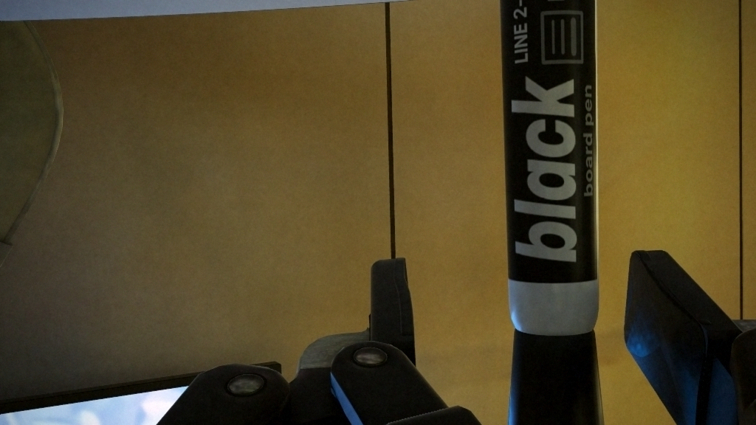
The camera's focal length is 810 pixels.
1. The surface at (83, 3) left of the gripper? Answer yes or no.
Yes
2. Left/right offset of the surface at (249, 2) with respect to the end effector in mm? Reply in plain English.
The left/right displacement of the surface at (249, 2) relative to the tool tip is 69 mm left.
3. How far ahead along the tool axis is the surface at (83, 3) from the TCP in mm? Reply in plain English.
Moving straight along its axis, the tool tip reaches the level of the surface at (83, 3) after 136 mm.
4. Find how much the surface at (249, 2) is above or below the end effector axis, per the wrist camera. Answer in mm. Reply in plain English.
The gripper's vertical error to the surface at (249, 2), expressed in its own frame, is 44 mm up.
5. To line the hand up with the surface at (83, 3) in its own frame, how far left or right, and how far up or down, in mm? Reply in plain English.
In the end effector's frame, pointing the fingers straight at the surface at (83, 3) calls for a shift of 125 mm left and 45 mm up.
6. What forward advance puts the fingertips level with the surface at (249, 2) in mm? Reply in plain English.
Ignoring sideways offset, the surface at (249, 2) is ahead of the fingertips along the tool axis by 141 mm.
